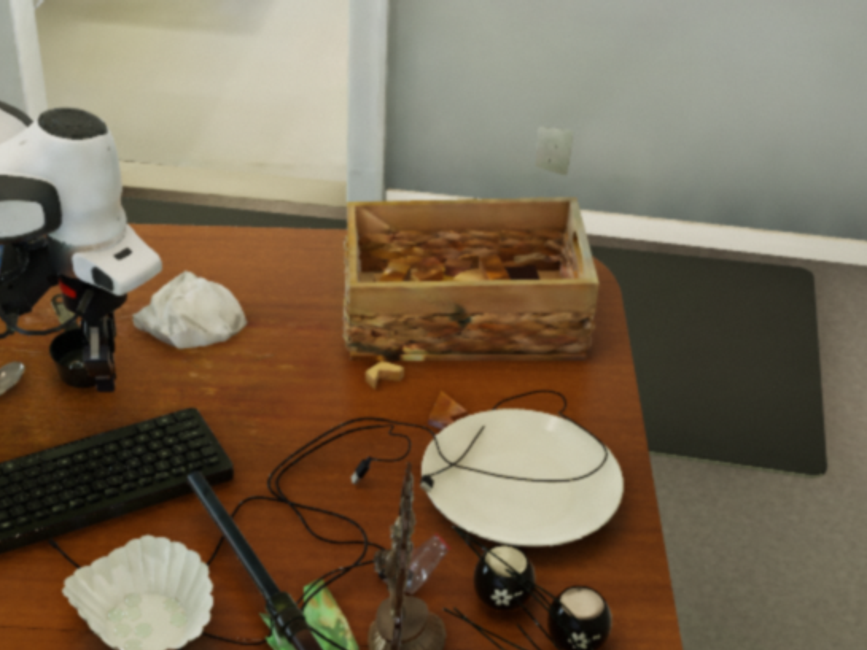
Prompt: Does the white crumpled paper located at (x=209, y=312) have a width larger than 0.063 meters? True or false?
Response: true

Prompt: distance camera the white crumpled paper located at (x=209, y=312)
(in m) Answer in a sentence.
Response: It's roughly 1.83 meters from the lens.

